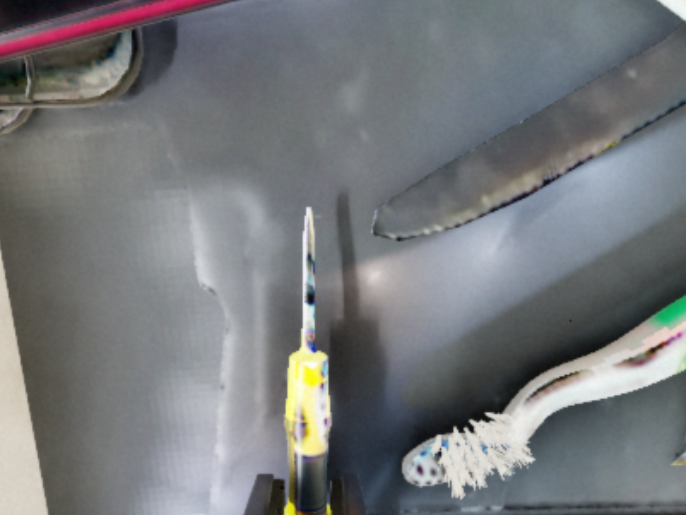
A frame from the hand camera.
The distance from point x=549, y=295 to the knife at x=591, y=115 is 5 centimeters.
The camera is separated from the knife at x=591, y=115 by 11 centimeters.
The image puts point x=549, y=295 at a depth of 13 centimeters.
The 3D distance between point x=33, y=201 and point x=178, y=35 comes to 6 centimeters.
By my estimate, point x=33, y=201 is 11 centimeters from the camera.
